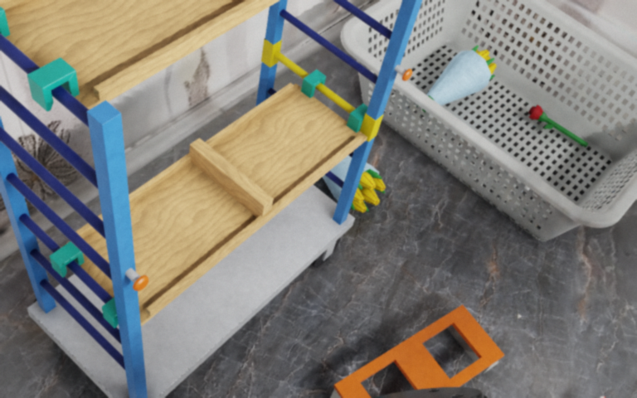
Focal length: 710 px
Question: depth from camera for the plastic basket at 607,208
Answer: 706 millimetres.

Question: Could you check which is nearer to the camera, the tulips at 472,65 or the shelf at 230,204?
Answer: The shelf.

Question: How far away does the orange holder at 487,356 sit from the point where this was shot?
Answer: 654 millimetres.

Question: Which of these is closer to the viewer: the trolley at 128,366 or the rose at 535,111?
Answer: The trolley.

Question: Is distance camera to the surface at 46,88 smaller than 700 millimetres?
Answer: Yep.

